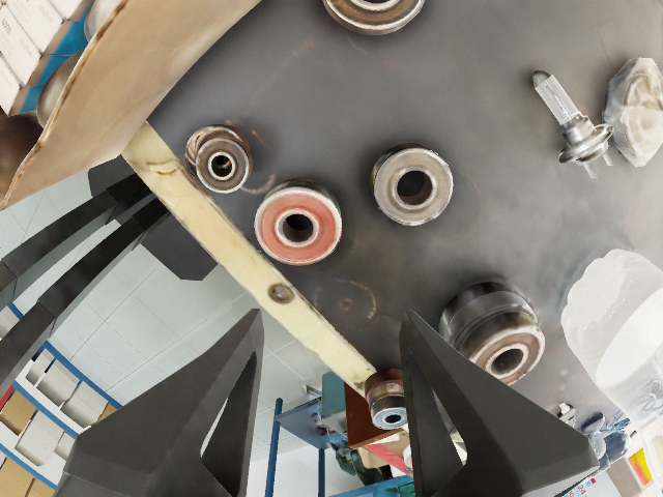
(1) Moving forward 3.8 cm along where it's aimed, does the hand stay short of the large bearing at (455,328)? Return a boolean.
Solution: False
(2) Which way to the large bearing at (455,328) from the tool tip, left or right? Reply in plain English.
Solution: Easy: right.
(3) What's the fingertip-to-target distance if the target is the headlight bulb at (585,142)? Roughly is fine. Reply in plain English.
Solution: About 13 cm from the headlight bulb at (585,142).
(4) Is the robot's tool lined up with the spot at pixel (439,208), allowing 3 cm of error? Return a boolean.
Solution: False
(5) Distance from the end of the fingers to the spot at pixel (312,262), please. Roughly is fine. Reply in plain English.
Solution: Distance is 4 cm.
